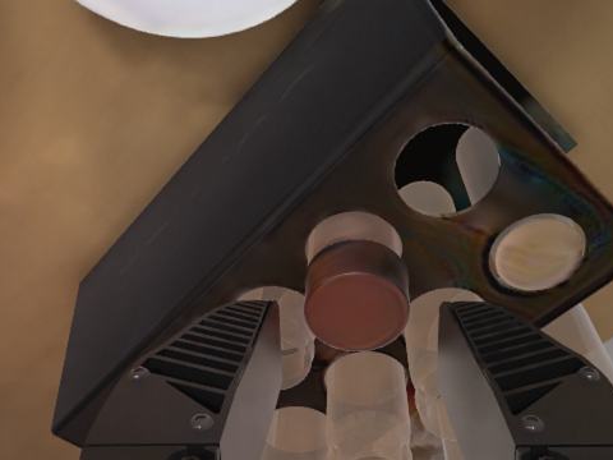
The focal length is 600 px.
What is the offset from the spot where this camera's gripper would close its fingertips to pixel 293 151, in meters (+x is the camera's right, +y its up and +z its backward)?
(-0.018, 0.052, -0.031)

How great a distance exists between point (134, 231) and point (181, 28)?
0.11 m

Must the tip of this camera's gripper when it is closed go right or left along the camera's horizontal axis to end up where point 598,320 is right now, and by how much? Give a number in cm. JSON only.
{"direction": "right", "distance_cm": 13.8}

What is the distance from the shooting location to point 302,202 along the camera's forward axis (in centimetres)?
18.1

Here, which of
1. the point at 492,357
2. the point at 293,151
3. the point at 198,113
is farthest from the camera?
the point at 198,113

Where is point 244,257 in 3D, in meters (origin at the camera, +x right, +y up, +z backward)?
(-0.020, -0.009, -0.193)

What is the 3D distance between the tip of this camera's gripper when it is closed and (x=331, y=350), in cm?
5.6

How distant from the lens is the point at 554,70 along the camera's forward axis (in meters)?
0.24

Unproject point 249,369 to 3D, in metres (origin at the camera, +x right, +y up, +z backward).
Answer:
(-0.011, -0.028, -0.122)

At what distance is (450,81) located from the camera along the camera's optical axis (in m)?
0.16

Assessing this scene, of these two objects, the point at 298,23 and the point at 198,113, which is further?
the point at 198,113

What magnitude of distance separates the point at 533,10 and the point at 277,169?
0.389ft

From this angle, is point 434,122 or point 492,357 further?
point 434,122

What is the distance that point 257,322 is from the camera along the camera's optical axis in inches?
5.50

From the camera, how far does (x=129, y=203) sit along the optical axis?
0.922 feet

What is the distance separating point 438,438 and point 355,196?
0.19 meters

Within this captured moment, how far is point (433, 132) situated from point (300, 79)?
0.07m

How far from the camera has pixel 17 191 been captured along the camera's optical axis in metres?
0.28

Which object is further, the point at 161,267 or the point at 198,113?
the point at 198,113

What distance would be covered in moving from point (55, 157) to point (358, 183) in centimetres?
15.6

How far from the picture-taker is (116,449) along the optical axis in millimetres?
98

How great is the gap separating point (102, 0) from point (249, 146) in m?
0.07

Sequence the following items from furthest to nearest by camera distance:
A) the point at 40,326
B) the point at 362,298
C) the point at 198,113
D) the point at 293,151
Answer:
the point at 40,326 → the point at 198,113 → the point at 293,151 → the point at 362,298

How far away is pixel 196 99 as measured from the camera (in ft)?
0.82

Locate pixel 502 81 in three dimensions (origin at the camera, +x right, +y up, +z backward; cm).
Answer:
(7.8, 5.9, -23.6)

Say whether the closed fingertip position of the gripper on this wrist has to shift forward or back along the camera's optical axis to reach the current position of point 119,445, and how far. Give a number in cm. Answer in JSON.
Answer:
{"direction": "back", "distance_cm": 6.1}

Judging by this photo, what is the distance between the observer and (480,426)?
0.12m
